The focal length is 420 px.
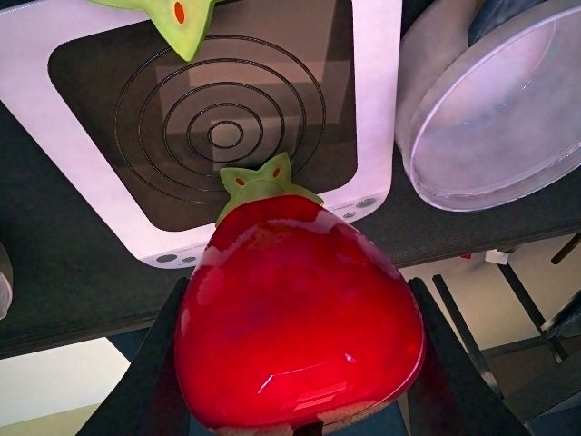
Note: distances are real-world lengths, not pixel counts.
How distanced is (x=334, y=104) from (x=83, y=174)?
11.6cm

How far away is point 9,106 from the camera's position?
0.511 ft

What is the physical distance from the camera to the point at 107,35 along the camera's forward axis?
14.4 cm

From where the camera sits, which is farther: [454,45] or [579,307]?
[579,307]

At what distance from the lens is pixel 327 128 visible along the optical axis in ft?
0.651

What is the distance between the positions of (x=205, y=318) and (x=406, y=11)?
181 mm

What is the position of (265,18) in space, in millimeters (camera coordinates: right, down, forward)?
(-9, -72, 152)

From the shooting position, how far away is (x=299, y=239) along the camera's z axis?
0.083 metres

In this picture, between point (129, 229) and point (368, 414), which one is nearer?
point (368, 414)

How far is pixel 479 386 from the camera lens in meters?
0.078

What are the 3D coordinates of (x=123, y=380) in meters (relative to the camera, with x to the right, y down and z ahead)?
(-0.031, 0.030, 0.079)

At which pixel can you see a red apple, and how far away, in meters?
[276,340], 0.071 meters

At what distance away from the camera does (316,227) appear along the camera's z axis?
0.087 metres

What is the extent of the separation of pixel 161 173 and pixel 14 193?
9.5cm

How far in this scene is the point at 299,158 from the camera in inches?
8.25

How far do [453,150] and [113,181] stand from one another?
194 mm

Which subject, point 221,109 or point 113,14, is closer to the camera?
point 113,14

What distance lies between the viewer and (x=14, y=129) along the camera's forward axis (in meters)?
0.200
